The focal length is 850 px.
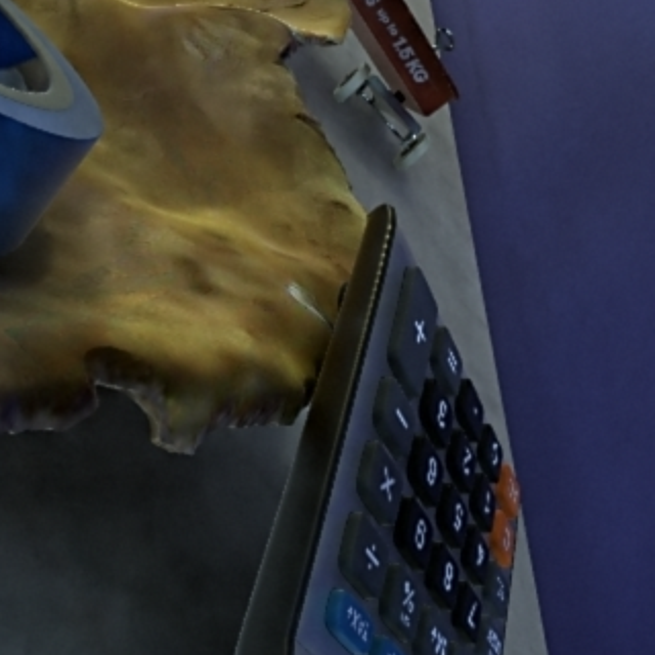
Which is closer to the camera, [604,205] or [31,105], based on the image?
[31,105]

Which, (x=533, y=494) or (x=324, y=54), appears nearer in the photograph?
(x=533, y=494)

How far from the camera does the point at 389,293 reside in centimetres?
16.0

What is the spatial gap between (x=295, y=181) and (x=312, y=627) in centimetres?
12.7

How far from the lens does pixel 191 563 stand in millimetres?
173

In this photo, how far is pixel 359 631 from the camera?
5.01 inches

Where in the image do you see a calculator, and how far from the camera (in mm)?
(375, 570), 135 mm

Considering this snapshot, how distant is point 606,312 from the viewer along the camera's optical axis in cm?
40.2

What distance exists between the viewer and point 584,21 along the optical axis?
582mm

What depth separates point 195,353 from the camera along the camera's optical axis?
130 mm

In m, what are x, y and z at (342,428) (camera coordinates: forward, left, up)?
(0.136, -0.002, -0.017)

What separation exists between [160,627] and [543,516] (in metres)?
0.23

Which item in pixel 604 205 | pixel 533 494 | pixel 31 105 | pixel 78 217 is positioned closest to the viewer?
pixel 31 105

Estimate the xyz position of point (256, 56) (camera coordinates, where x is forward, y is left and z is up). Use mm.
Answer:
(235, 19, 70)

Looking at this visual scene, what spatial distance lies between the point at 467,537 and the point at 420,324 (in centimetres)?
5.1

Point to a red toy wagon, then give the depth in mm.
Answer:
(430, 78), 407 mm

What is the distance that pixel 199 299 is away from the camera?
152mm

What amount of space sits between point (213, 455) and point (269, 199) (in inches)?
2.47

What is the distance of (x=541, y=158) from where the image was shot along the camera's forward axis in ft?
1.71
